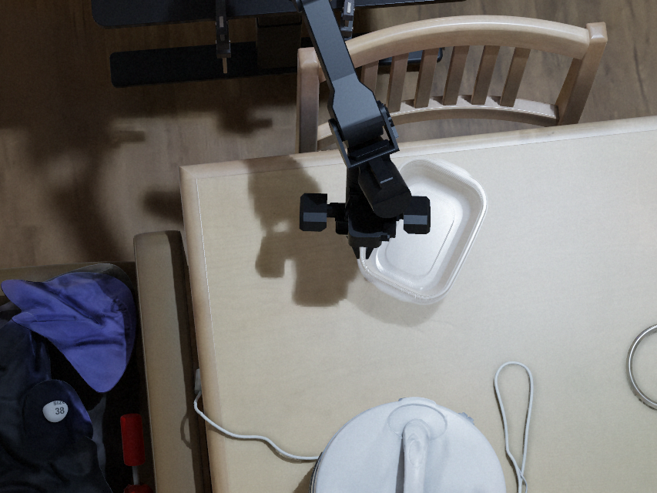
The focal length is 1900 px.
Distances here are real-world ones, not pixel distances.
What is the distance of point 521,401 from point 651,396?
0.197 metres

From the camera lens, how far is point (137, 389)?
314.2 cm

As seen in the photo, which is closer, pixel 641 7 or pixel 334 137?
pixel 334 137

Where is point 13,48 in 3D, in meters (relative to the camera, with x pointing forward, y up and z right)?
(3.706, 0.385, -0.614)

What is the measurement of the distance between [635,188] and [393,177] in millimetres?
505

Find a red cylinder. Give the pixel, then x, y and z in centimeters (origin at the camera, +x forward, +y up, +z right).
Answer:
[131,427], at (299.8, -28.5, -31.1)

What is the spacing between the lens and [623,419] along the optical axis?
2.851m

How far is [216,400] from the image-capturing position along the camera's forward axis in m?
2.832

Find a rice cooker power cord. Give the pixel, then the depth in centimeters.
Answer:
(520, 481), 281.7 centimeters

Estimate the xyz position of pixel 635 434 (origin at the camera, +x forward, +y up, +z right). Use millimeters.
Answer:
(2848, -281, 459)

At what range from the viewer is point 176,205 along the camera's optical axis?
12.032 ft

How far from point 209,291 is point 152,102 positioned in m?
0.923

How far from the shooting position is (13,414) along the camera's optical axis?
300.0 cm

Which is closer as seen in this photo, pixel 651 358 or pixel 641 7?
pixel 651 358

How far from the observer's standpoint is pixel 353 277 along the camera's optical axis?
2870 mm

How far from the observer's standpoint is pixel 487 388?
112.23 inches

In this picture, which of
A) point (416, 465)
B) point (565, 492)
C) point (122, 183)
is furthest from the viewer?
point (122, 183)

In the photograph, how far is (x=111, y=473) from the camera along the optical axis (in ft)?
10.146

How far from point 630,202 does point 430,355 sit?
0.389m

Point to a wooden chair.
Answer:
(563, 39)
